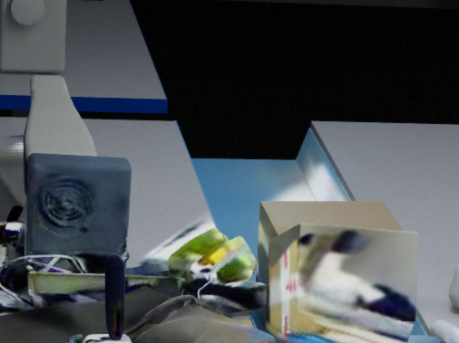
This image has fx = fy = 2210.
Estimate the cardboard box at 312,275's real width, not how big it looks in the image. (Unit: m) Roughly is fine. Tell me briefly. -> 0.3 meters, roughly.
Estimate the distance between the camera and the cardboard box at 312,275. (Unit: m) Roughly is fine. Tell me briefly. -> The cardboard box at 312,275 sits about 3.9 meters away.
